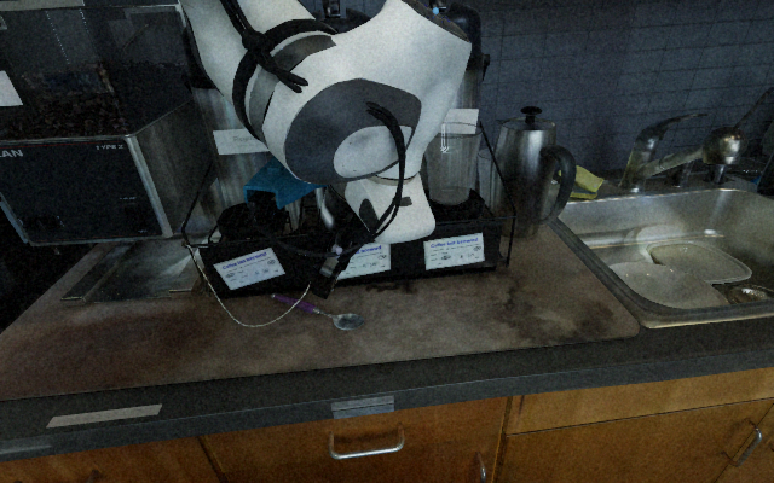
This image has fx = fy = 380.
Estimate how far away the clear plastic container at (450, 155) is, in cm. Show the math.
Real size ≈ 14.1 cm
Endpoints: (440, 203), (458, 122)
Size in pixels = √((458 - 440)² + (203 - 122)²) = 83 px
Distance from the camera = focal length · real size / size in pixels = 380 · 14.1 / 83 = 64.6 cm
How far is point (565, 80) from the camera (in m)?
0.89
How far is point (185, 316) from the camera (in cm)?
59.4
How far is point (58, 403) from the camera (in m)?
0.47
